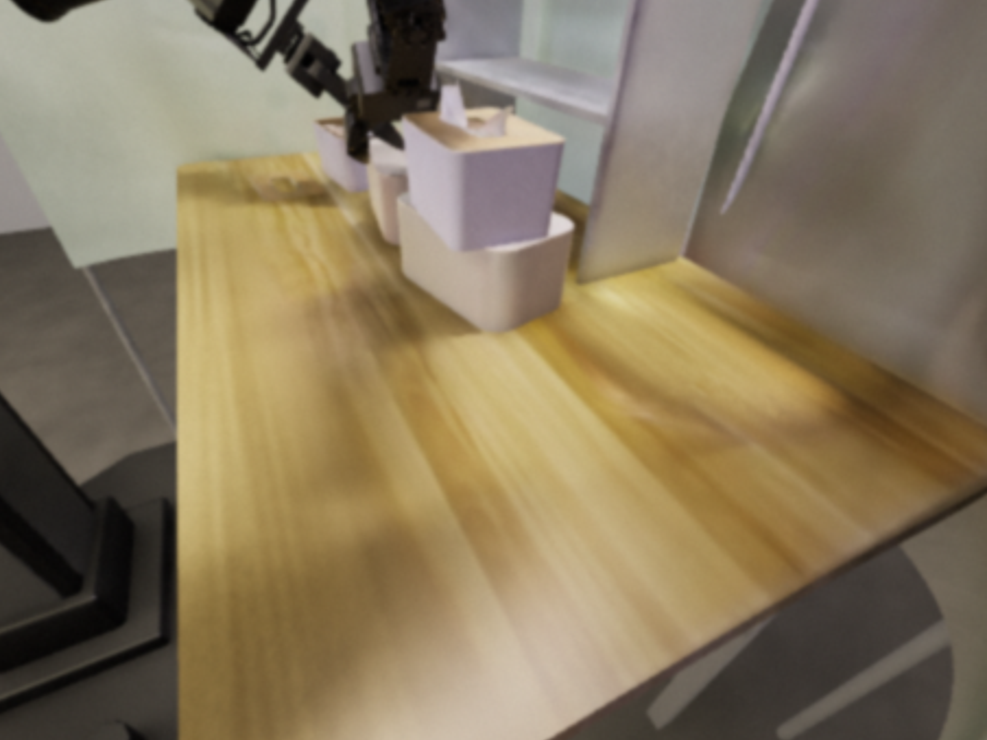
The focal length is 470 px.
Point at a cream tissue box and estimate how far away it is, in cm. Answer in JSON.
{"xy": [520, 273], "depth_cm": 42.5}
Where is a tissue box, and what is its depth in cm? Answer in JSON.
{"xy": [496, 204], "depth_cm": 38.3}
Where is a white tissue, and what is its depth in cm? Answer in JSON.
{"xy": [448, 97], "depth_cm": 40.7}
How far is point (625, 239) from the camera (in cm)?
52.0
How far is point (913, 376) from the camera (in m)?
0.408
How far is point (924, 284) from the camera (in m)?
0.393
